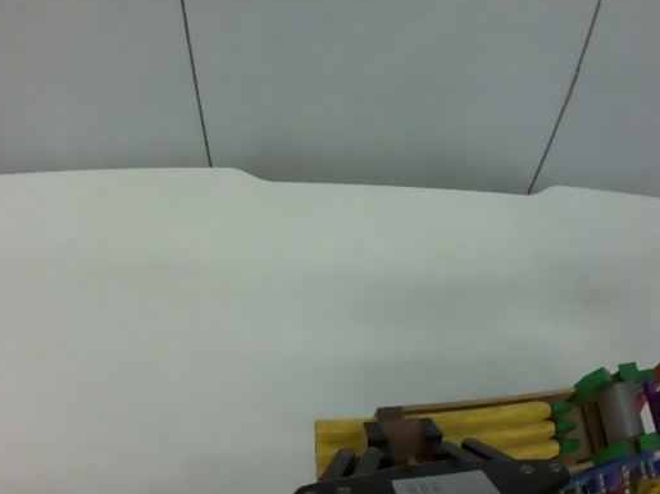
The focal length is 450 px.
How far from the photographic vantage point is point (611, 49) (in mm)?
376

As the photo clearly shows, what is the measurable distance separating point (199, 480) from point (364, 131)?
1.244ft

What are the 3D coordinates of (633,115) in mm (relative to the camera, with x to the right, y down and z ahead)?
(365, -157, 434)

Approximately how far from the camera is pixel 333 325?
1.256 feet

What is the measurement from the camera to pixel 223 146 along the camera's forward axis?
19.52 inches

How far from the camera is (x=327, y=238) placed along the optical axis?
1.463 ft

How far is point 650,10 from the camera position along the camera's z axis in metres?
0.334

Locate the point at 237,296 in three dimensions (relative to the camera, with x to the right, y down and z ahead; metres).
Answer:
(-0.083, 0.045, 0.397)

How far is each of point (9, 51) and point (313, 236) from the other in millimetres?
400

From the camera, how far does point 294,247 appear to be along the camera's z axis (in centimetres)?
43.7

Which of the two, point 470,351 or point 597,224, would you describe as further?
point 597,224

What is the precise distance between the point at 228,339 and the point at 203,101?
0.254m

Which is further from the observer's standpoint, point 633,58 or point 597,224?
point 597,224

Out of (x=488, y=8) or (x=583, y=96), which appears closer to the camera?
(x=488, y=8)

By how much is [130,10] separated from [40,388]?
364mm

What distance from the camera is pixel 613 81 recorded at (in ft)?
1.326

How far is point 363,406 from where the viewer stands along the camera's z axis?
336mm
